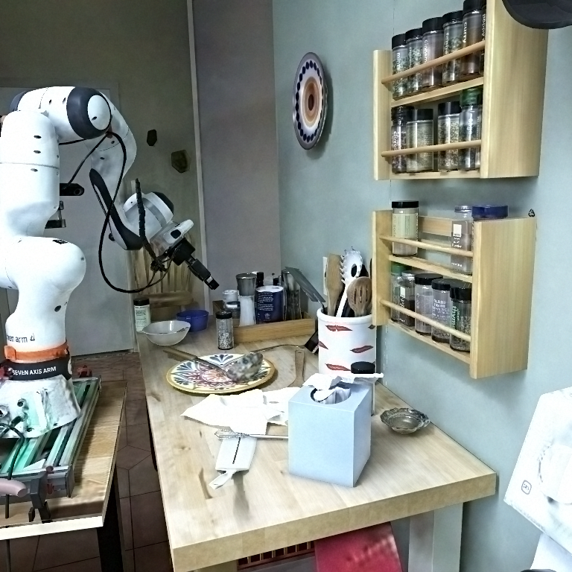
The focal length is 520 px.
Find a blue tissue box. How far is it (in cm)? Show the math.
Location: (316, 453)
Opposite edges: (319, 480), (338, 375)
Size in the image = sqrt((338 - 319)^2 + (480 - 375)^2) = 107 px
Real size: about 17.3 cm
Distance = focal length * real size / size in the image = 520 * 17.3 / 107 = 84.1 cm
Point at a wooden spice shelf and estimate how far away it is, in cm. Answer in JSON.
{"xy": [508, 62], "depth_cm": 69.0}
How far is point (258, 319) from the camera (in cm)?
162.8
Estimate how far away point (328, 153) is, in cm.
144.1
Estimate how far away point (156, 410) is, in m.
1.140
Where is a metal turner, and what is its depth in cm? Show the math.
Location: (296, 273)
Opposite edges: (290, 267), (324, 308)
Size in the image = sqrt((324 - 290)^2 + (308 - 267)^2) = 53 px
Real size: about 13.5 cm
Distance = focal length * real size / size in the image = 520 * 13.5 / 53 = 132.5 cm
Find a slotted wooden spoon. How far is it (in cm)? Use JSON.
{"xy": [357, 284], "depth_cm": 112.5}
